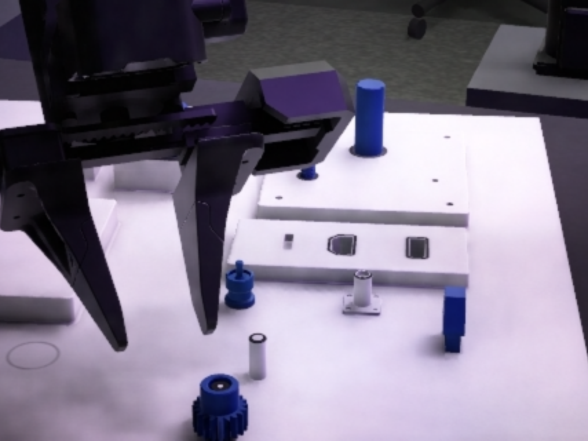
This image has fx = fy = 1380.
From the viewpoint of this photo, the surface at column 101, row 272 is 0.532m away.
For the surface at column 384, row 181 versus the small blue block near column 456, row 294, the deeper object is the surface at column 384, row 181.
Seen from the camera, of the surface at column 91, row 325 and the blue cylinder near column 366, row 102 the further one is the blue cylinder near column 366, row 102.
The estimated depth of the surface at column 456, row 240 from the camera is 0.688m.
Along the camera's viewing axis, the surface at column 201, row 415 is 0.548m out.
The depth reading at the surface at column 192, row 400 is 0.575m.
